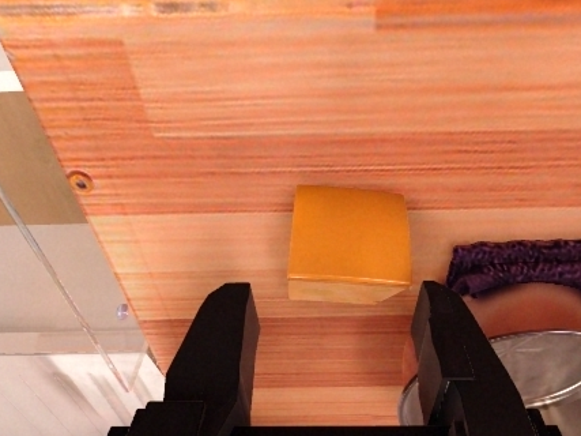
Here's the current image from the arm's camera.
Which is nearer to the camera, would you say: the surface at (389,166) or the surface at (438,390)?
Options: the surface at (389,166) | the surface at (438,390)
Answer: the surface at (438,390)
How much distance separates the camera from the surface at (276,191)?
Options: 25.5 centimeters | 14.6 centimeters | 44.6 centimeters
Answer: 14.6 centimeters
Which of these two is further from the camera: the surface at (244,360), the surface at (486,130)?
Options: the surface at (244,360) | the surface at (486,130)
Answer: the surface at (486,130)
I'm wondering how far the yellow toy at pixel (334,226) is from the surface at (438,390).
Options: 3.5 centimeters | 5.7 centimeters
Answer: 5.7 centimeters
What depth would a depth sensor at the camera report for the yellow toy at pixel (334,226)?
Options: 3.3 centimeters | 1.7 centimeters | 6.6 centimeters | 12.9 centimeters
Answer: 12.9 centimeters
